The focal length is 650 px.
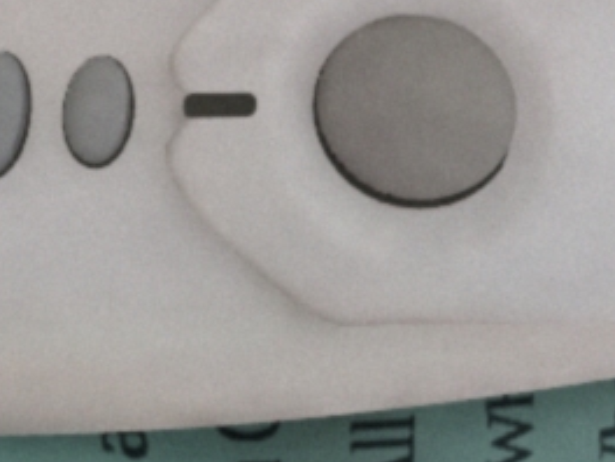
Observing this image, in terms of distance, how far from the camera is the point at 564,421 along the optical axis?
0.079 meters

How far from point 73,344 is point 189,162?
0.016m

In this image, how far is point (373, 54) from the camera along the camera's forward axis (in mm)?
44

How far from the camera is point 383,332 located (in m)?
0.047

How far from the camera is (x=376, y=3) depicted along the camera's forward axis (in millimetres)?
45

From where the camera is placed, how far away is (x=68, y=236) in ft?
0.144

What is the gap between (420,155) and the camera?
0.044 metres

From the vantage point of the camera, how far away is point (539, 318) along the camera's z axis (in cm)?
4.7

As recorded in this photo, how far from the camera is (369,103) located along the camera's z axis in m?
0.044

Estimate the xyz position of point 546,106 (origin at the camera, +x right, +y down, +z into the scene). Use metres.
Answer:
(0.018, -0.009, 0.046)

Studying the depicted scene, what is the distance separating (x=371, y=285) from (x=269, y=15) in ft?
0.066

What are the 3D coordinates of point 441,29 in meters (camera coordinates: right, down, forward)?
(0.010, -0.014, 0.045)

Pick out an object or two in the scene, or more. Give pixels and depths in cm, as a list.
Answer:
- white remote [329, 92]: 4.4 cm

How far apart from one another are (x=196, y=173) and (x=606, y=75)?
32mm
